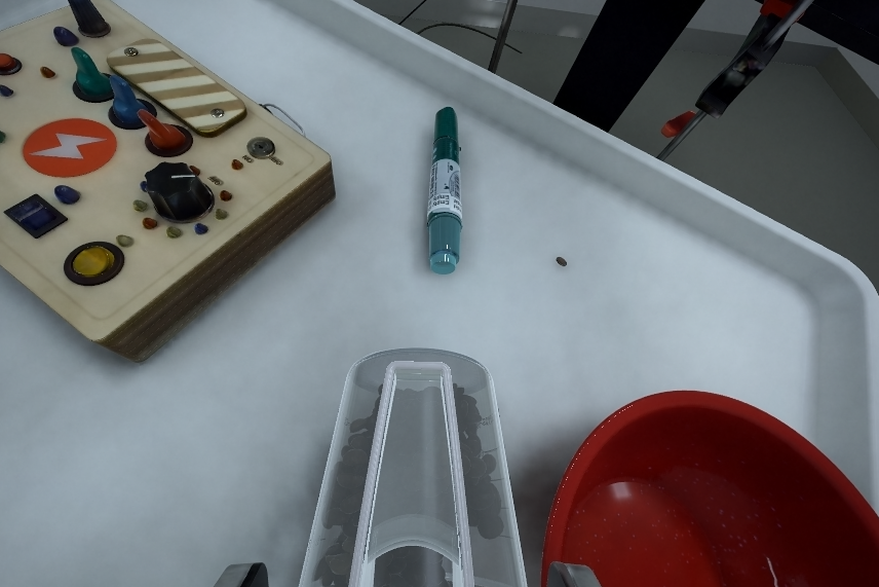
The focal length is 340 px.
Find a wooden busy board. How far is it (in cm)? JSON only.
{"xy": [167, 211], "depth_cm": 16.7}
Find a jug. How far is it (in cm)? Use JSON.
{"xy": [384, 574], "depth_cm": 9.4}
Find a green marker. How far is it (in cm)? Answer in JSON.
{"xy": [443, 262], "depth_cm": 20.3}
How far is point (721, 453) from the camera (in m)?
0.174
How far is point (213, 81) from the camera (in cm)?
20.2
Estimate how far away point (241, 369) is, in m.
0.180
